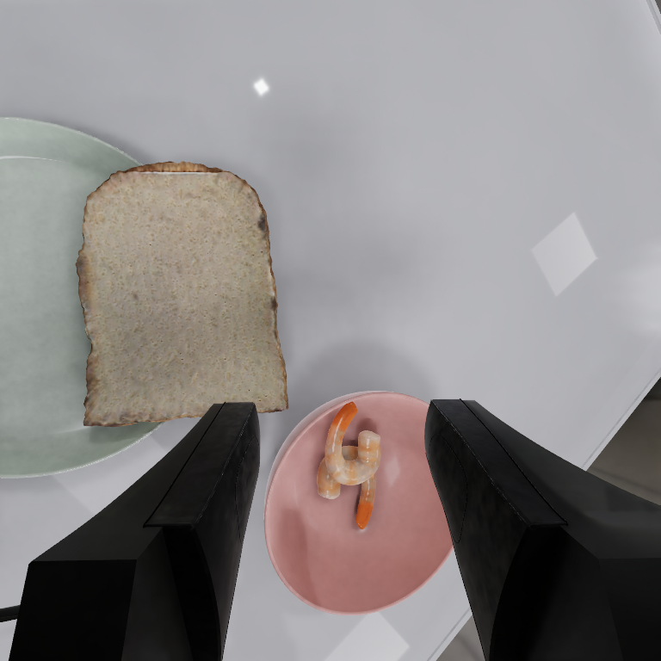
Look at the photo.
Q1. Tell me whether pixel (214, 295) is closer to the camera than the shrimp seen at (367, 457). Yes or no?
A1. yes

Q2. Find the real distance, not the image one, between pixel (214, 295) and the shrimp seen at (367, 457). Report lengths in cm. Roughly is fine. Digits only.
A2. 14

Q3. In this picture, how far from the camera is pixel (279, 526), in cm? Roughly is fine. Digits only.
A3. 23

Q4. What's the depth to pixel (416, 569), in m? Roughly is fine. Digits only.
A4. 0.24

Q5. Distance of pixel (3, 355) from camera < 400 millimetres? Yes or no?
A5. yes

